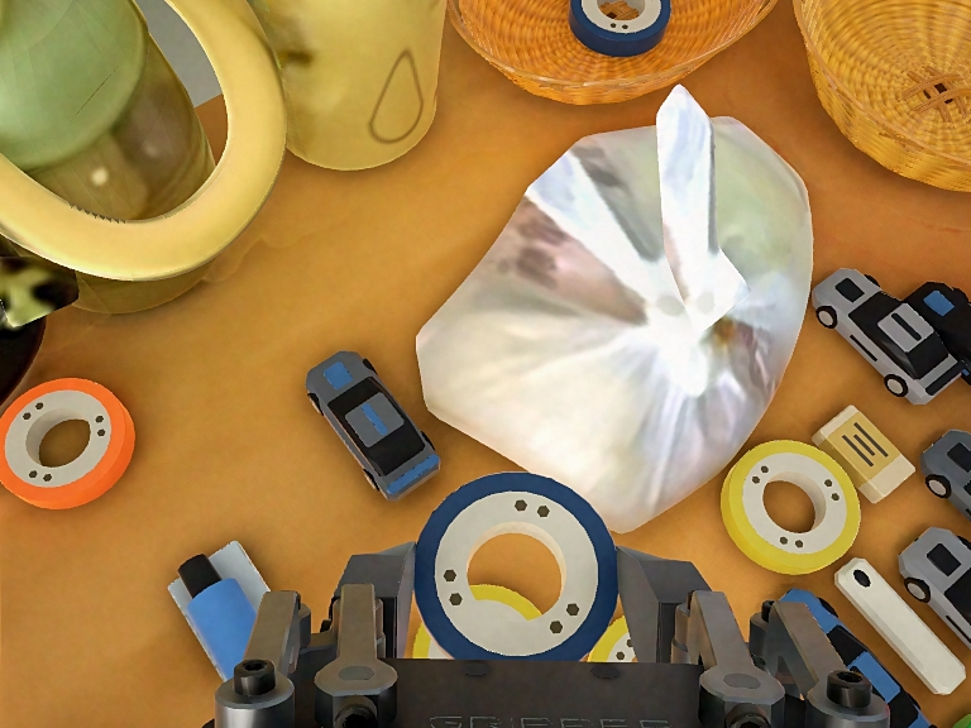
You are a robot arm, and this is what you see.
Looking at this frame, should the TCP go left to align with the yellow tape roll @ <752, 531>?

Nope.

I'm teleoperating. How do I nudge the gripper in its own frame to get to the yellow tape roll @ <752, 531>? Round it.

The hand-frame displacement from the fingertips to the yellow tape roll @ <752, 531> is 4 inches to the right, 1 inch down and 4 inches forward.

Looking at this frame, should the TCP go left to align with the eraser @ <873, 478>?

Nope.

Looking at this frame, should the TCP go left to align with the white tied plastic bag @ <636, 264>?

Nope.

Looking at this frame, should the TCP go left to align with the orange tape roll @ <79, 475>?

Yep.

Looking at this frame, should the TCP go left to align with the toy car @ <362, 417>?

Yep.

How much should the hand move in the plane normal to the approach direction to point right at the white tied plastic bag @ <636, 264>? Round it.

The gripper should go 2 inches to the right and 3 inches up.

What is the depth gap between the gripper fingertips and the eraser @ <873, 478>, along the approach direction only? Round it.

The eraser @ <873, 478> is 5 inches ahead.

